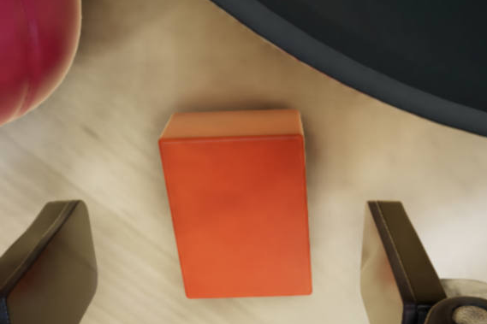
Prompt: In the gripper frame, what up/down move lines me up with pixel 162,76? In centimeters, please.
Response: 3.2 cm up

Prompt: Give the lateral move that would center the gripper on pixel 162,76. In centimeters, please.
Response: 1.4 cm to the left

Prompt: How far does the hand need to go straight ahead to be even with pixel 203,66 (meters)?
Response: 0.014 m

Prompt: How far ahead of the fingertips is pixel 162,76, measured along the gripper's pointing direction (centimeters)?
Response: 1.4 cm

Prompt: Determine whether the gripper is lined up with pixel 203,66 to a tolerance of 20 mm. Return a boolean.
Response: False

